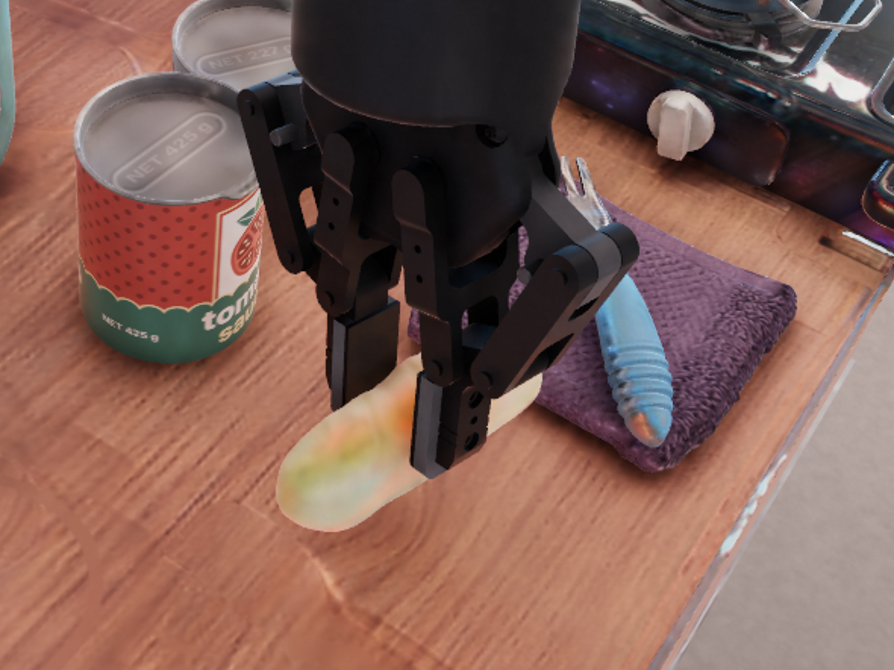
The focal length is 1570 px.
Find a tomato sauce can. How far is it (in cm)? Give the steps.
Location: (194, 173)
Opposite edges: (164, 71), (175, 363)
Size in pixels = √((175 − 164)² + (363 − 71)²) = 292 px
True size ≈ 10.3 cm
Distance = focal length × true size / size in pixels = 1570 × 10.3 / 292 = 55.4 cm
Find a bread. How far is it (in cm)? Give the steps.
Location: (340, 485)
Opposite edges: (335, 411), (397, 496)
Size in pixels = √((397 − 335)² + (496 − 411)²) = 105 px
True size ≈ 3.2 cm
Distance = focal length × true size / size in pixels = 1570 × 3.2 / 105 = 47.8 cm
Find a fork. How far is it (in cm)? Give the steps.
Location: (649, 390)
Opposite edges: (606, 372), (663, 353)
Size in pixels = √((663 − 606)² + (372 − 353)²) = 60 px
True size ≈ 2.2 cm
Distance = focal length × true size / size in pixels = 1570 × 2.2 / 60 = 57.6 cm
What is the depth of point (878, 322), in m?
1.558
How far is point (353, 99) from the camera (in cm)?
39.6
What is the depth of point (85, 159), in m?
0.526
